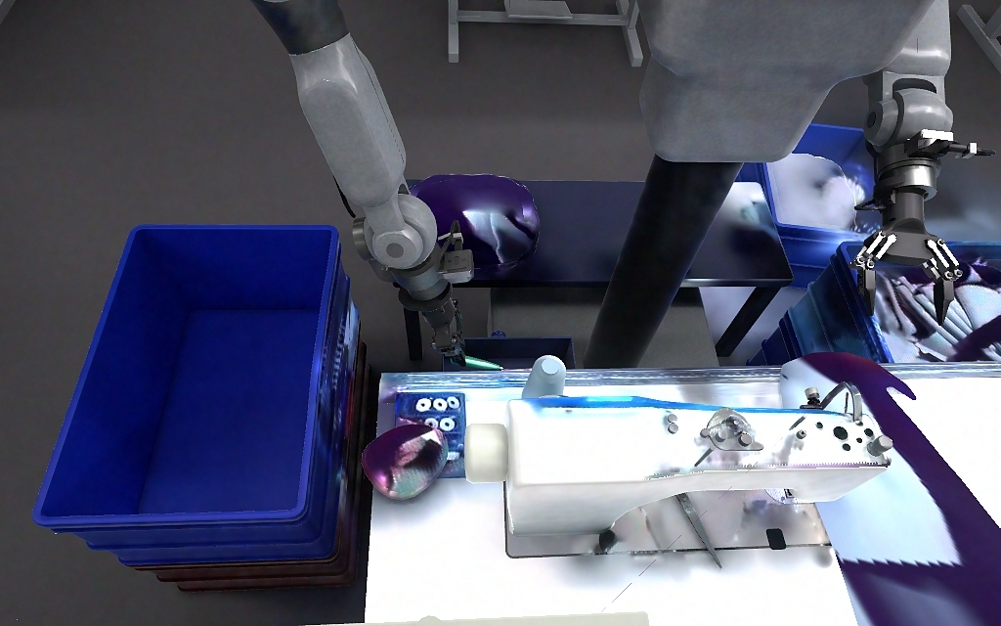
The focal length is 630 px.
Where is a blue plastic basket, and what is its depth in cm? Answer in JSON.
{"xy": [220, 461], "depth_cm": 131.6}
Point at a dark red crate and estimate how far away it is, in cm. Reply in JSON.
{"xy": [265, 576], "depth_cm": 136.0}
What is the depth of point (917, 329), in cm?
137.8
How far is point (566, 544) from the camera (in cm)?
87.3
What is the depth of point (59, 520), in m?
0.952
